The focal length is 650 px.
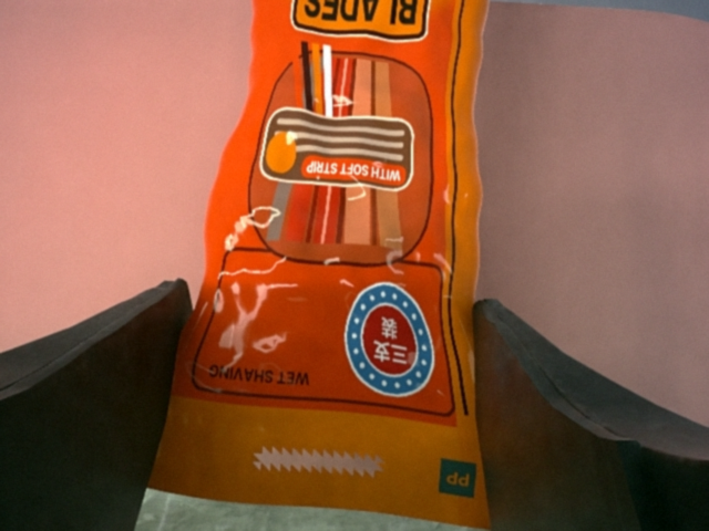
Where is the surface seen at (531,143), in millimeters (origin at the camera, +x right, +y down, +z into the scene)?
(62, -43, 229)

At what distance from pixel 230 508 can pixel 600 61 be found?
0.439 m

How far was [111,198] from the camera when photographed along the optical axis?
0.221m

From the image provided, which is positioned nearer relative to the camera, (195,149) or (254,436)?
(254,436)

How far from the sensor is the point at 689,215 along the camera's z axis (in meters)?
0.220

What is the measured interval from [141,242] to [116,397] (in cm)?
11.3

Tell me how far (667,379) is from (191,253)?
157 millimetres

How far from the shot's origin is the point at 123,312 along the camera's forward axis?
0.119 meters

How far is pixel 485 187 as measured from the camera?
0.223 m

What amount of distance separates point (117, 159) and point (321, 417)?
0.436ft

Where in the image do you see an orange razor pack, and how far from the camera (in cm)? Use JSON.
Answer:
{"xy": [307, 290], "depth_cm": 13.8}

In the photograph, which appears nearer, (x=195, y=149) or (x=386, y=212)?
(x=386, y=212)

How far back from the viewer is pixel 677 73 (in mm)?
239

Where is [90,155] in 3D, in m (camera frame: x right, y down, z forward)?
(-0.092, -0.038, 0.226)

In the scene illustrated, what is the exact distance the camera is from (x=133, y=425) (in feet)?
0.395

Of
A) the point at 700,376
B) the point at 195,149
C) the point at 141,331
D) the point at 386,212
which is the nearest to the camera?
the point at 141,331

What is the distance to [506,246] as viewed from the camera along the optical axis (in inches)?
8.52

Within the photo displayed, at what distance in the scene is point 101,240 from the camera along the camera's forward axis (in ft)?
0.710
